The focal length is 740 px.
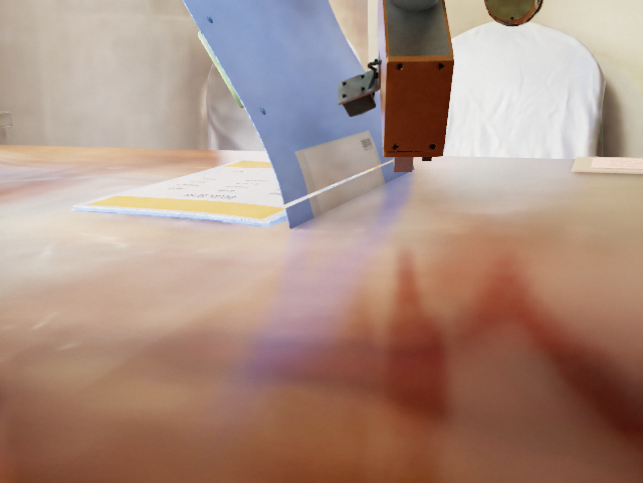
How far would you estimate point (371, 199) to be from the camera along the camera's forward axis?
69.8 cm

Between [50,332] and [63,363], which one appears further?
[50,332]

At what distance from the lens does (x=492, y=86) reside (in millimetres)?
1504

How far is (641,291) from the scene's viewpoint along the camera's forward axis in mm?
420

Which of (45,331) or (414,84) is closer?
(45,331)

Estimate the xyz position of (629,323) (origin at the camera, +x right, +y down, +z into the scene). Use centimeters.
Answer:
(15.6, 4.2, 37.3)

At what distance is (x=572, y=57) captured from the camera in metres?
1.429

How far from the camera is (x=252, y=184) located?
0.766 meters

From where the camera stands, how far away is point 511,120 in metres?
1.492

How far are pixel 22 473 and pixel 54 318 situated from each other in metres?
0.161

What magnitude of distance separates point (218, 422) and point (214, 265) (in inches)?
8.72

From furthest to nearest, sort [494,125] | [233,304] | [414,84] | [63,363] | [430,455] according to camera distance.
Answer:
1. [494,125]
2. [414,84]
3. [233,304]
4. [63,363]
5. [430,455]

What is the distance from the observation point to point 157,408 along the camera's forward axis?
298mm

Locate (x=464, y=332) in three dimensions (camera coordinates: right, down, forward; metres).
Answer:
(0.072, 0.045, 0.367)

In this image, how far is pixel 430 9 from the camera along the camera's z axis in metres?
0.513

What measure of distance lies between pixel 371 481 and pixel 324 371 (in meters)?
0.088

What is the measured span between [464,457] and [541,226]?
35.3 centimetres
